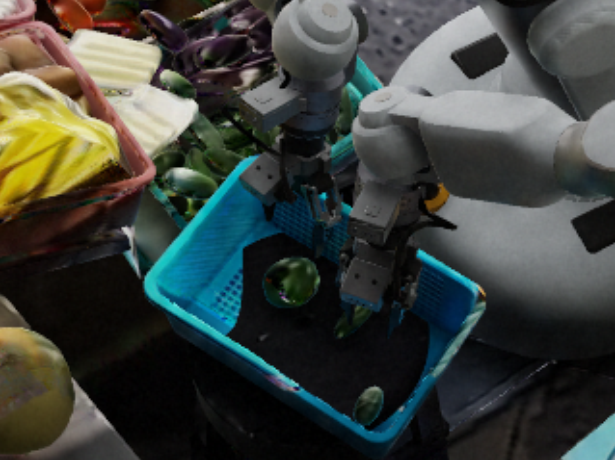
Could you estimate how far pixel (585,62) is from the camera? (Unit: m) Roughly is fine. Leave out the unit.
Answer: 2.3
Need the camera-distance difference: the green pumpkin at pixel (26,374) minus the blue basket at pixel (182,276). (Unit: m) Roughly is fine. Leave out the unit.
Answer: -0.4
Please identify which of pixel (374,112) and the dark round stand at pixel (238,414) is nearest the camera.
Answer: pixel (374,112)
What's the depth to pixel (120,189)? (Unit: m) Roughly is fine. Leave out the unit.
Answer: 2.3
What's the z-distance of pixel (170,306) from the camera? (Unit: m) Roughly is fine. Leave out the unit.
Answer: 2.3
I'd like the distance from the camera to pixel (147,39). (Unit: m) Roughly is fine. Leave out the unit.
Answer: 2.6
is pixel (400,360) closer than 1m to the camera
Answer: no
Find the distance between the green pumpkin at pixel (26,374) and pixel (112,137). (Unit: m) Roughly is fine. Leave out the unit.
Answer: 0.4
